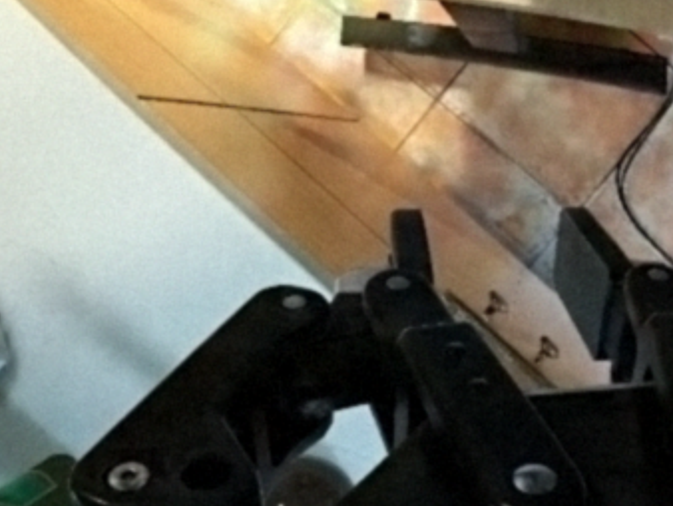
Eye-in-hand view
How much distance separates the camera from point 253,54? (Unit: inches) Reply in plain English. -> The distance from the camera to point 253,54 is 45.3 inches.
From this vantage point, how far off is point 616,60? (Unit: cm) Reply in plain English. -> Point 616,60 sits 116.4 centimeters from the camera.
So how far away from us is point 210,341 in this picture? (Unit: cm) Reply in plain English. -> The depth of point 210,341 is 10.8 centimeters.
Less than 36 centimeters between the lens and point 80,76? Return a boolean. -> false
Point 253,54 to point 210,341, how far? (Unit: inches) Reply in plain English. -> Point 253,54 and point 210,341 are 43.6 inches apart.
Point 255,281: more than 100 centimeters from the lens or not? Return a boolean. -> false
